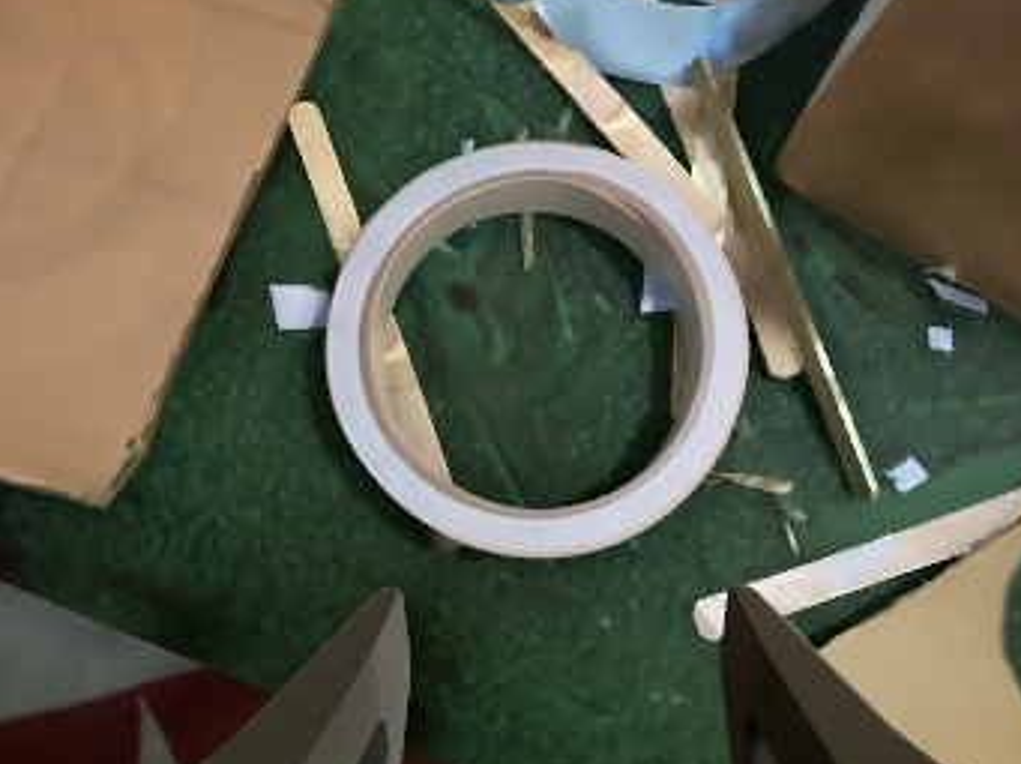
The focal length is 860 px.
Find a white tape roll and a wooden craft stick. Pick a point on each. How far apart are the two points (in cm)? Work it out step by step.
White tape roll: at (600, 187), depth ≈ 20.7 cm
Wooden craft stick: at (750, 190), depth ≈ 21.9 cm
Difference across the image ≈ 3.9 cm
Depth difference = 21.9 - 20.7 = 1.2 cm
Straight-line distance = √(difference across the image² + depth difference²) = √(3.9² + 1.2²) = 4.1 cm
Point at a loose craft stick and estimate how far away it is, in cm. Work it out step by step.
Pixel: (770, 328)
Opposite edges: (724, 213), (790, 377)
Span in pixels = √((790 - 724)² + (377 - 213)²) = 177 px
Actual span ≈ 4.7 cm
Depth = focal length × actual span / span in pixels = 860 × 4.7 / 177 = 22.8 cm
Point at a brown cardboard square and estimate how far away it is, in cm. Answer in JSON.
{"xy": [112, 109], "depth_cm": 21.5}
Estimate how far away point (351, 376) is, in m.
0.192
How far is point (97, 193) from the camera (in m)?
0.210
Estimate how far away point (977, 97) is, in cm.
17.3
